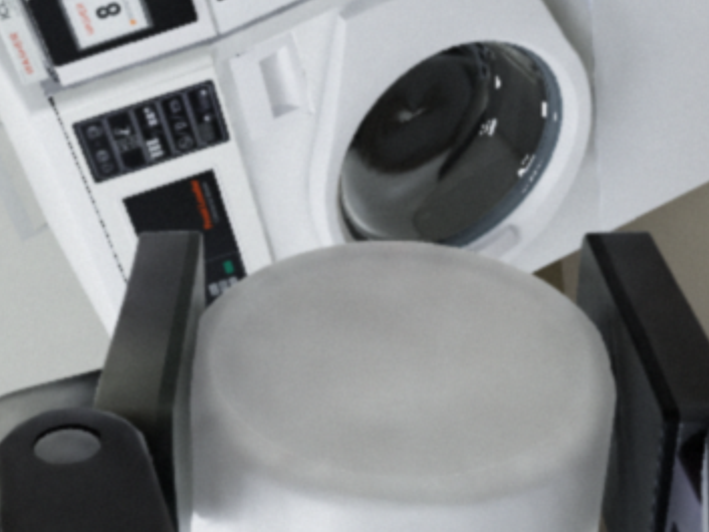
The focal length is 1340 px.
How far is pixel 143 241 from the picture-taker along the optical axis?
138mm

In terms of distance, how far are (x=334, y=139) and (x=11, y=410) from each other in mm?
1754

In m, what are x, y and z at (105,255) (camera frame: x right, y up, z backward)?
(-0.356, 0.014, -1.897)

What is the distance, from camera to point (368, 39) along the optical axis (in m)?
1.792

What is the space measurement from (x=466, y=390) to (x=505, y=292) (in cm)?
1.6

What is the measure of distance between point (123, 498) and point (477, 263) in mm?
60

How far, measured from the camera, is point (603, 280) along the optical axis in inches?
5.24

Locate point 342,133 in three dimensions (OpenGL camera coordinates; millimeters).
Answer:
(-17, 185, -1862)

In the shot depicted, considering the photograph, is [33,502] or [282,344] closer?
[33,502]

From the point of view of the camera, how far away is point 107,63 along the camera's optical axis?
171.8cm

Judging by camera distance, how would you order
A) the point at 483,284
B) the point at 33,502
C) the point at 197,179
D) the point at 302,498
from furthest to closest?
1. the point at 197,179
2. the point at 483,284
3. the point at 302,498
4. the point at 33,502

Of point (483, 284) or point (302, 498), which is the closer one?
point (302, 498)

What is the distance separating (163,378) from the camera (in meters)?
0.114

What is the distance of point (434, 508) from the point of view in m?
0.114

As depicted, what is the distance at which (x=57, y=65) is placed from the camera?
5.552 ft

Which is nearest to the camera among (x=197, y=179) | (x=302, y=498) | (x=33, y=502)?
(x=33, y=502)

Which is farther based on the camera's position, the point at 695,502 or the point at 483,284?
the point at 483,284

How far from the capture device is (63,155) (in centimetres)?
176.3

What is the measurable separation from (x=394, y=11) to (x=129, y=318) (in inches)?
66.99

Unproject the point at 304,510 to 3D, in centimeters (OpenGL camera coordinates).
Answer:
(-0.4, -2.1, -11.6)

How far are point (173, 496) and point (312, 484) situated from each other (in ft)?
0.039

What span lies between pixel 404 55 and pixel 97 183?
45.6 centimetres

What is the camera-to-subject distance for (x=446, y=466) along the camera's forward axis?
0.389ft
